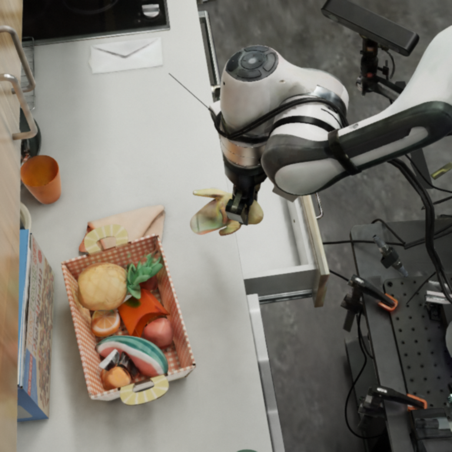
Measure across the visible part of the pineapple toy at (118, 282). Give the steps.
Real span: about 14.1 cm
Edge pixels: (77, 292), (157, 273)
Span in pixels = sqrt((157 - 77)^2 + (292 - 273)^2) = 82 px
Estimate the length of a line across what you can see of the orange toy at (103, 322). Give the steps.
Real span: about 5.2 cm
Edge pixels: (90, 322), (119, 322)
Span in pixels = 119 - 90 = 29 px
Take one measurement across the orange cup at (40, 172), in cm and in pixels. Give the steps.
Real span: about 9.5 cm
Edge pixels: (40, 155), (40, 202)
Span in pixels = 202 - 155 = 47 px
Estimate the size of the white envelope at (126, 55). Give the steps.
Real span: about 17.0 cm
Edge pixels: (88, 60), (161, 51)
Span in pixels = sqrt((161 - 88)^2 + (60 - 51)^2) = 74 px
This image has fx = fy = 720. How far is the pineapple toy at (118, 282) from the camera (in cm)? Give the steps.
Distance = focal length * real span / span in pixels = 720 * 14.1 / 82 = 123.8 cm
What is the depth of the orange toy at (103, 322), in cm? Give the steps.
Distance = focal length * real span / span in pixels = 720 * 5.2 / 29 = 129.1 cm
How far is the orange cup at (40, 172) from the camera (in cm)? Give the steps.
Distance = focal length * real span / span in pixels = 720 * 9.5 / 47 = 145.5 cm
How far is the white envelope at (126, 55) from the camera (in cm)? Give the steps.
Distance = focal length * real span / span in pixels = 720 * 17.0 / 74 = 165.4 cm
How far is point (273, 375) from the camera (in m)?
2.18
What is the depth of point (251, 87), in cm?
94.6
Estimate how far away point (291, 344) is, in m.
2.23
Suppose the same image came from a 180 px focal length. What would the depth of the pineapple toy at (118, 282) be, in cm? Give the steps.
Distance = focal length * real span / span in pixels = 180 * 14.1 / 82 = 31.0 cm
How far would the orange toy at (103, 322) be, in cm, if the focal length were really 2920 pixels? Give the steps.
Distance = focal length * real span / span in pixels = 2920 * 5.2 / 29 = 523.6 cm
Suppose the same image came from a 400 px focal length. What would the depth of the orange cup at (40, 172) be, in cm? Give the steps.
Distance = focal length * real span / span in pixels = 400 * 9.5 / 47 = 80.9 cm
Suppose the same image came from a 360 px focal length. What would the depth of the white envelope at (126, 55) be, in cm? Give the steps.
Distance = focal length * real span / span in pixels = 360 * 17.0 / 74 = 82.7 cm
